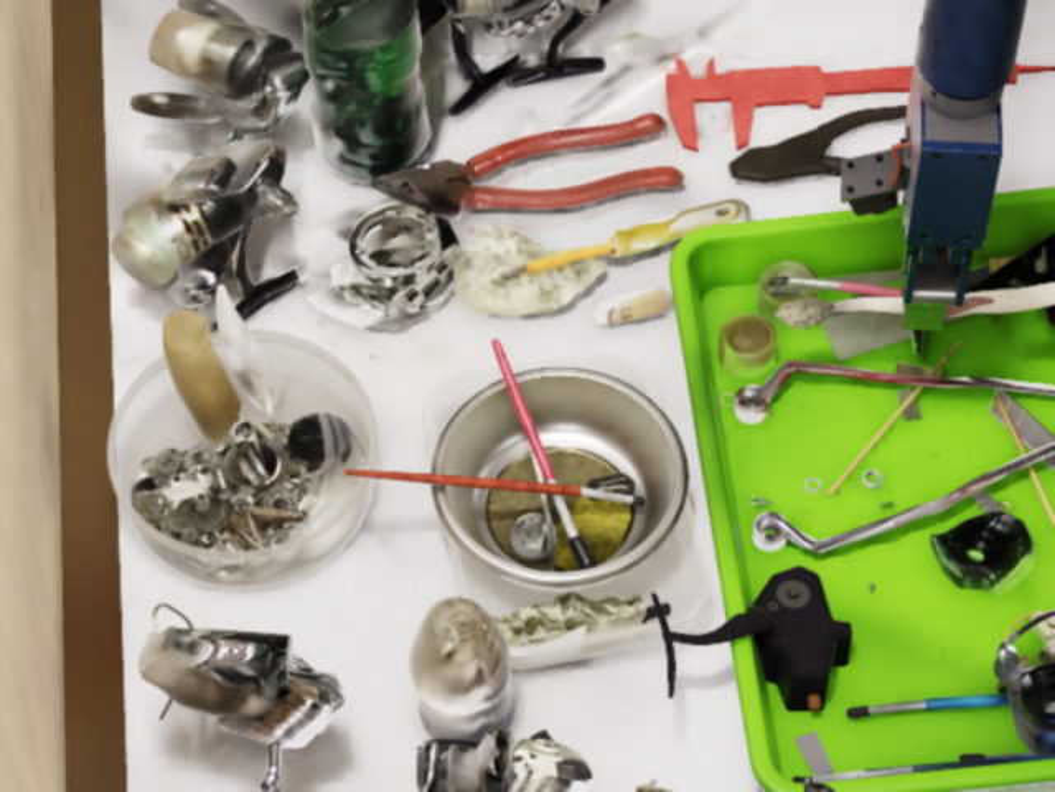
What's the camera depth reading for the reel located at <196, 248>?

about 1.67 metres

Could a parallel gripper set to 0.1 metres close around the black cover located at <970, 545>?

yes

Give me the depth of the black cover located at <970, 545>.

about 1.61 metres

